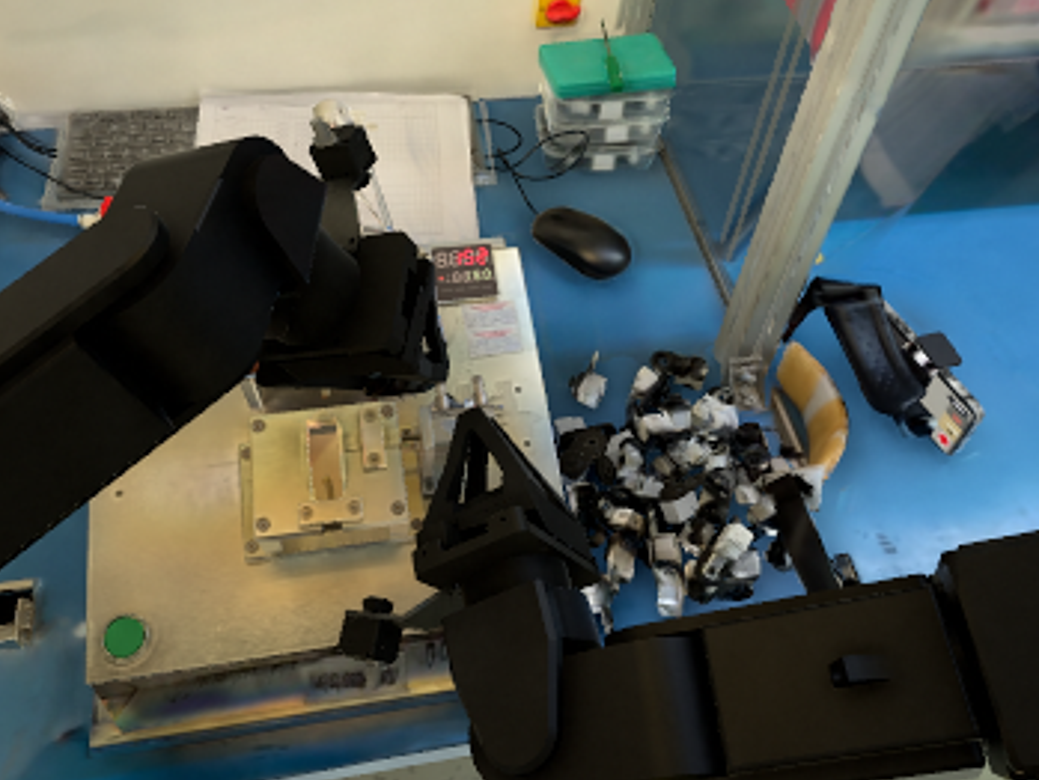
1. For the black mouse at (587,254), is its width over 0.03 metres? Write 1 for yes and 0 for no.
1
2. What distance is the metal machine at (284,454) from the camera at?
0.631 metres from the camera.
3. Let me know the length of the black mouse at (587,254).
Maybe 0.105 metres.
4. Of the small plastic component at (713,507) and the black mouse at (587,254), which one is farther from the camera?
Probably the black mouse.
